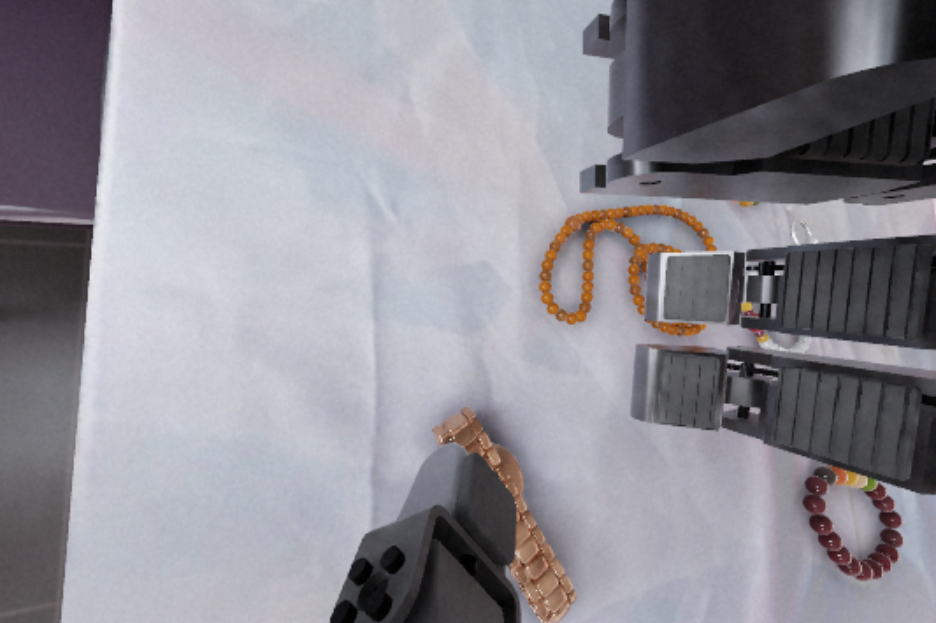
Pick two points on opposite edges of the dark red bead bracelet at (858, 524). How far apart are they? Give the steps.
True span ≈ 7.3 cm
Edge pixels: (820, 466), (890, 572)
Apparent span = √((890 − 820)² + (572 − 466)²) = 127 px
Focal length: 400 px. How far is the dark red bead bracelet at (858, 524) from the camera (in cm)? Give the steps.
Distance from the camera = focal length × true span / apparent span = 400 × 7.3 / 127 = 23.0 cm
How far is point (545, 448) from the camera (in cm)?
17.2
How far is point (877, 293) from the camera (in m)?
0.09
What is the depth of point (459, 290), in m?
0.17
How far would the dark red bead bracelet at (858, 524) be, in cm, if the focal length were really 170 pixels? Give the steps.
Distance from the camera = focal length × true span / apparent span = 170 × 7.3 / 127 = 9.8 cm
